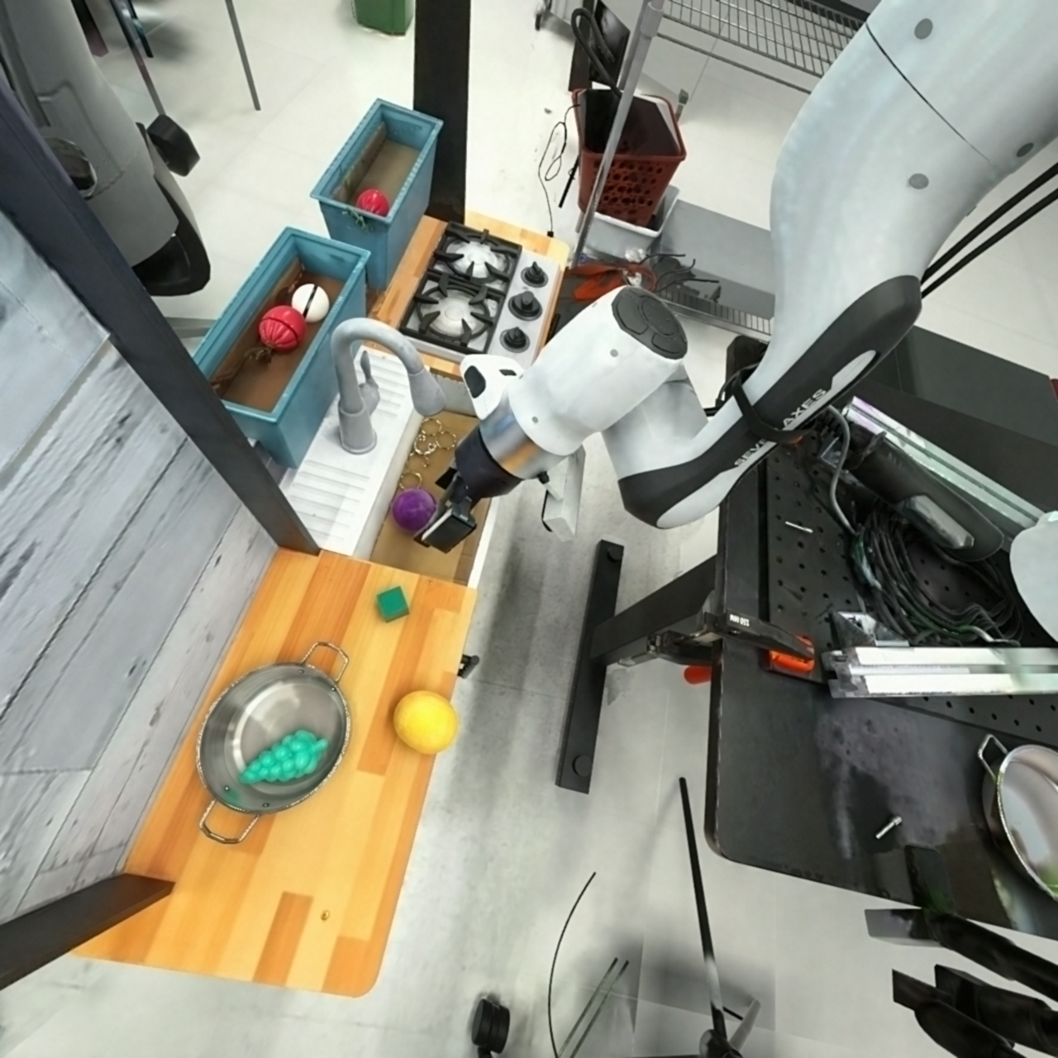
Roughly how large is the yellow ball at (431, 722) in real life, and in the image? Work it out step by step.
True size ≈ 6.4 cm
Edges: (394, 722), (457, 722)
Size in the image = 457 - 394 = 63 px
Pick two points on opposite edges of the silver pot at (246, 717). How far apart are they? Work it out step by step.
True size ≈ 13.6 cm
Edges: (234, 682), (309, 796)
Size in the image = sqrt((309 - 234)^2 + (796 - 682)^2) = 136 px
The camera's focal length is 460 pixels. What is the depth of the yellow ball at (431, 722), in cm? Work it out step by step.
Distance = focal length * true size / size in the image = 460 * 6.4 / 63 = 46.7 cm
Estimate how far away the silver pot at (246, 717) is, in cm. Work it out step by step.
Distance = focal length * true size / size in the image = 460 * 13.6 / 136 = 46.0 cm
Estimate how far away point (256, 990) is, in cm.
81.5
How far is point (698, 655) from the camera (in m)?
0.48
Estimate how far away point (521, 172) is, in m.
1.92
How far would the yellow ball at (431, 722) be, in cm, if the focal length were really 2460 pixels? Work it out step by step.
Distance = focal length * true size / size in the image = 2460 * 6.4 / 63 = 249.9 cm
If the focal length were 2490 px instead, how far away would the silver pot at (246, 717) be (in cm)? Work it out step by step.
Distance = focal length * true size / size in the image = 2490 * 13.6 / 136 = 249.0 cm
